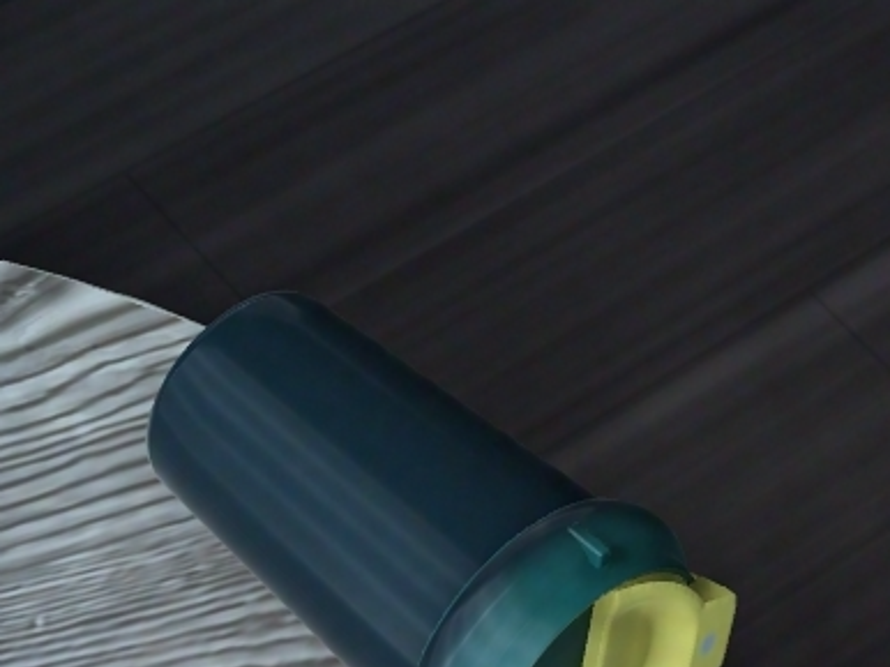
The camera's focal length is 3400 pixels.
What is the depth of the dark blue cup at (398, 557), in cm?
85.3
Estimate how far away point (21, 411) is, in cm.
93.0
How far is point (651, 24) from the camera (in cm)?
247.7
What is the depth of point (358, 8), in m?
2.454
